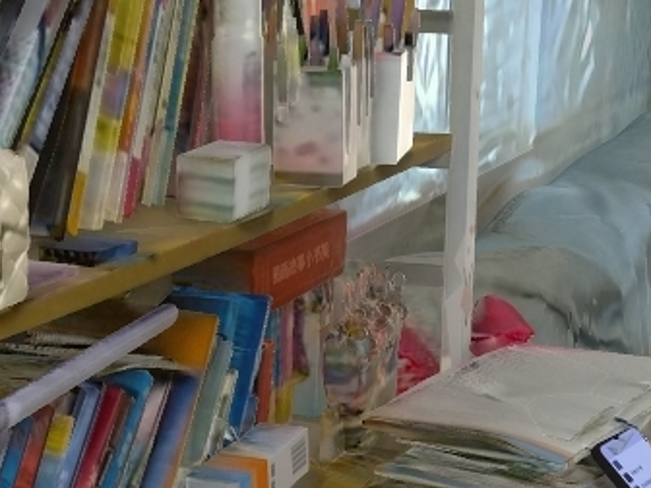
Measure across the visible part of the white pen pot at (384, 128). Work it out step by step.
Physical size ~ 11.5 cm
Opposite edges: (389, 23), (389, 164)
Apparent size = 164 - 23 = 141 px
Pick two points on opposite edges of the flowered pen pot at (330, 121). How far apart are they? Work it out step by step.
Physical size ~ 6.4 cm
Opposite edges: (273, 93), (356, 93)
Apparent size = 356 - 273 = 83 px
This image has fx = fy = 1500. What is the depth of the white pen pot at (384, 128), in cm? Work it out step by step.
Depth = focal length * physical size / apparent size = 1500 * 11.5 / 141 = 122.3 cm
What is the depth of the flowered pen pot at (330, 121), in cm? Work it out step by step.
Depth = focal length * physical size / apparent size = 1500 * 6.4 / 83 = 115.7 cm
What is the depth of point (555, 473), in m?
1.228
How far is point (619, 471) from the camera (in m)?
1.210
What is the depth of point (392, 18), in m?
1.253
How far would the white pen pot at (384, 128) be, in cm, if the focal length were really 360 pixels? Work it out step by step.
Depth = focal length * physical size / apparent size = 360 * 11.5 / 141 = 29.4 cm
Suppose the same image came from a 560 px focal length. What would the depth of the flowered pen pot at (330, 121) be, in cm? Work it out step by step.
Depth = focal length * physical size / apparent size = 560 * 6.4 / 83 = 43.2 cm
